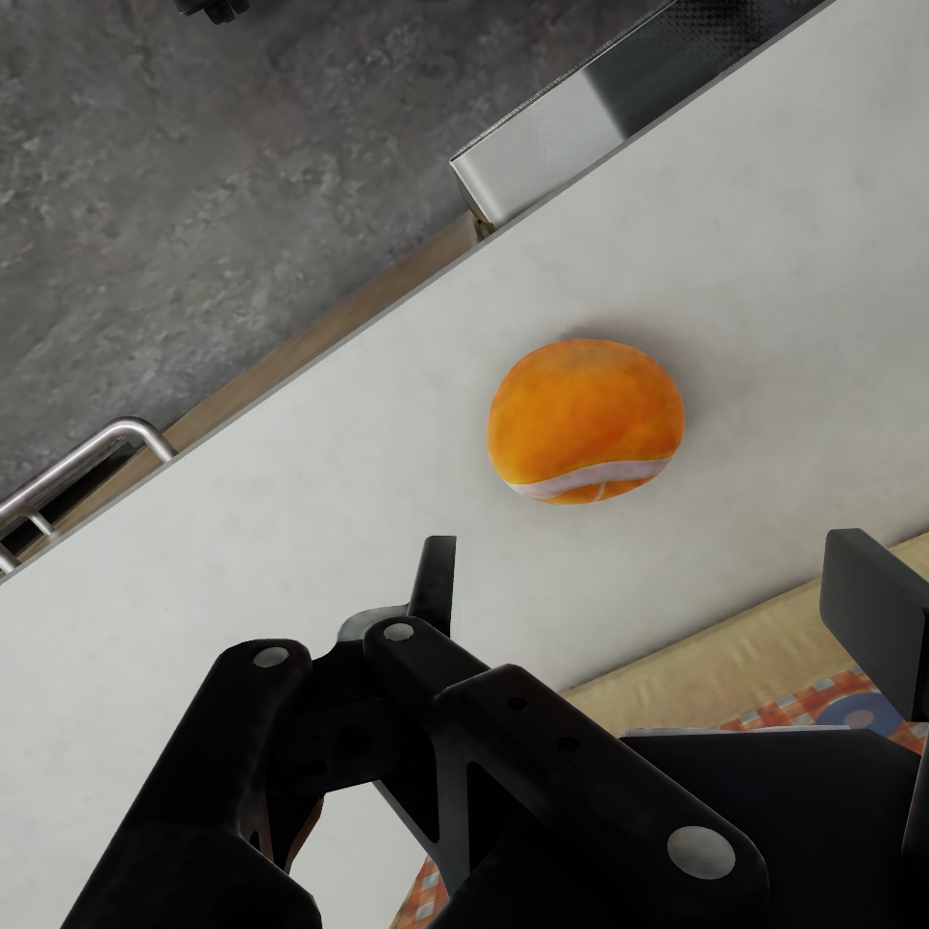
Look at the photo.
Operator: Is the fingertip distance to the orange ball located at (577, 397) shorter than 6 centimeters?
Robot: yes
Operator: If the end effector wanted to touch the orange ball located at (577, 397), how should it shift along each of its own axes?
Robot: 1.0 centimeters to the left, 3.2 centimeters up, 2.3 centimeters forward
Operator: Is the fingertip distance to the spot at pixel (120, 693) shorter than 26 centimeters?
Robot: yes
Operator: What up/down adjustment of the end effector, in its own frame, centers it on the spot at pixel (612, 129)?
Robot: 10.6 centimeters up
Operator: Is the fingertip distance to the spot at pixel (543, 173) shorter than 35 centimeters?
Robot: yes
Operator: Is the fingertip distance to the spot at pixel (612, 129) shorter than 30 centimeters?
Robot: yes
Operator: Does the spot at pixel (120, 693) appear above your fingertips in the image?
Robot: no
